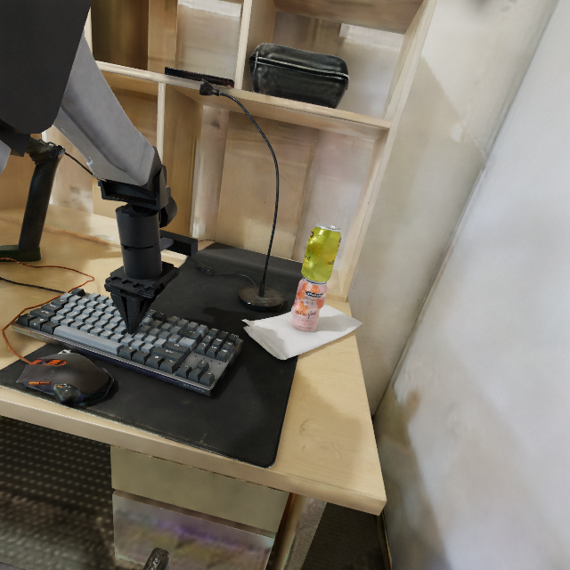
Looking at this photo, is the pink soda can at 310,302 or point 294,240 farther from where the picture was taken?
(A) the pink soda can at 310,302
(B) point 294,240
Answer: B
depth from camera for the black zipped case at 330,71
(A) 690mm
(B) 300mm
(C) 455mm
(D) 1046mm
Answer: A
So how far away from us is point 127,84 in this picture?
(A) 313mm
(B) 1465mm
(C) 876mm
(D) 524mm
Answer: C
hey which is further back, point 0,251 or the yellow soda can at 327,242
(A) the yellow soda can at 327,242
(B) point 0,251
Answer: B
Measure point 510,307 to the black gooseneck desk lamp at 254,294, straight line.
(A) 621mm
(B) 1194mm
(C) 323mm
Answer: A
How far apart, point to point, are point 0,251 and the yellow soda can at 327,242?
(A) 759mm
(B) 1229mm
Answer: A
Please tell me the depth of the black computer mouse at 64,378 as seen from the camera.
(A) 727mm
(B) 380mm
Answer: B
Which of the white folded paper at 283,344 and the black gooseneck desk lamp at 254,294 is at the greater distance from the camera?
(A) the black gooseneck desk lamp
(B) the white folded paper
Answer: A
